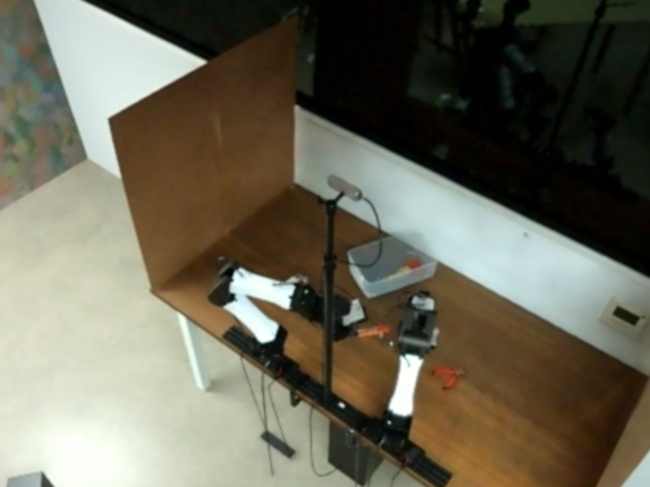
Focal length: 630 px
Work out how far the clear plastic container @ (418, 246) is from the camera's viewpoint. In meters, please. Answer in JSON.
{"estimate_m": 2.46}
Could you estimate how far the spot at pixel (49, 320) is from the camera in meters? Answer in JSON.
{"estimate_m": 3.15}
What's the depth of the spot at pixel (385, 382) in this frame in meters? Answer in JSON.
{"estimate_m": 2.07}
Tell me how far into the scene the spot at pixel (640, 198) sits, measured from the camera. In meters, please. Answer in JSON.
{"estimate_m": 1.81}
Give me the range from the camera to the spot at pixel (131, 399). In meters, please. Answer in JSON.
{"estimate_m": 2.84}
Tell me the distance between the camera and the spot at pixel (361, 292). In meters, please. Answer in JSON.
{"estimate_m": 2.34}
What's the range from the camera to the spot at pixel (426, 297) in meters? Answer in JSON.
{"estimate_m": 1.87}
